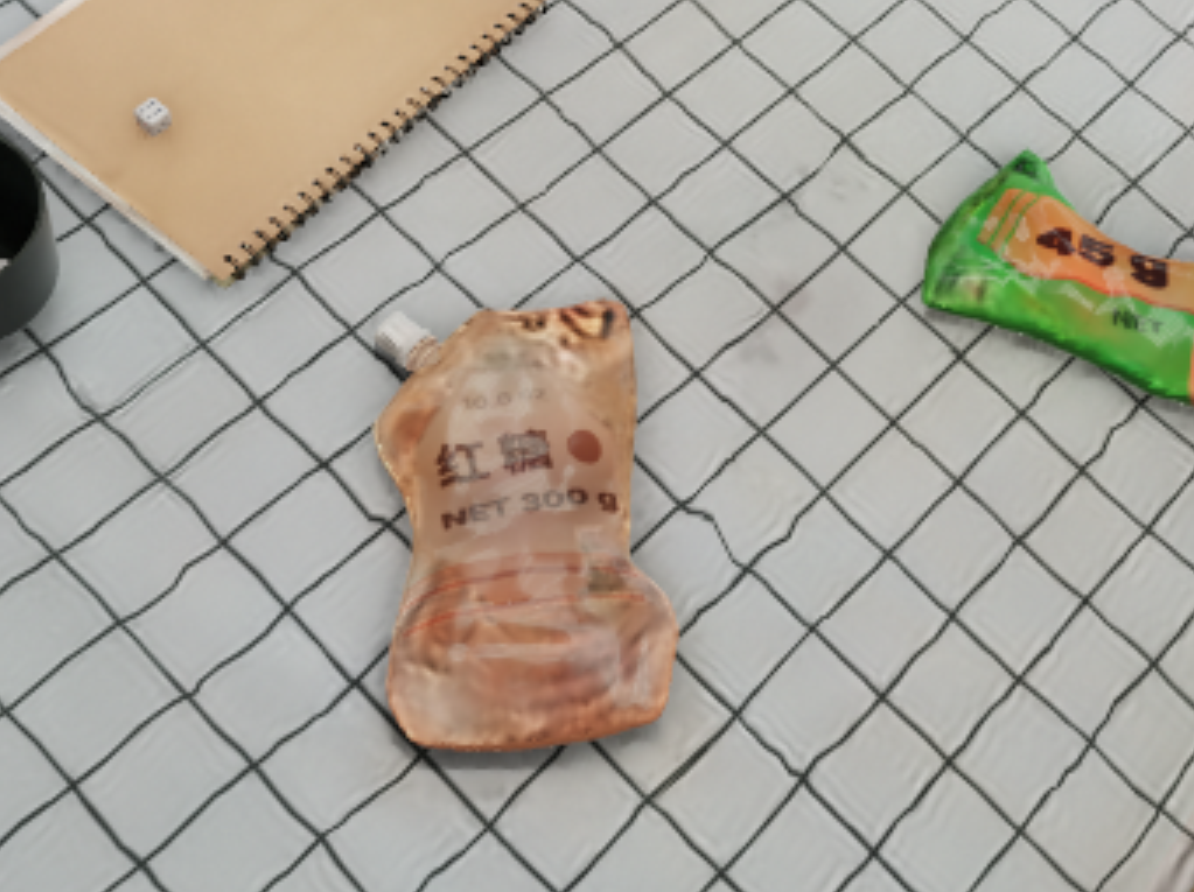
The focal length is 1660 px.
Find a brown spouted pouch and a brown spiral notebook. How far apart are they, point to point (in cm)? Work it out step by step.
Brown spouted pouch: pixel (477, 414), depth ≈ 66.8 cm
Brown spiral notebook: pixel (313, 43), depth ≈ 74.9 cm
Gap across the image ≈ 18.3 cm
Depth gap = 74.9 − 66.8 = 8.1 cm
Total distance = √(gap across the image² + depth gap²) = √(18.3² + 8.1²) = 20.0 cm
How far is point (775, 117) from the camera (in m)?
0.80
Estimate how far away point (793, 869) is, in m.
0.63
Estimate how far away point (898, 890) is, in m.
0.63
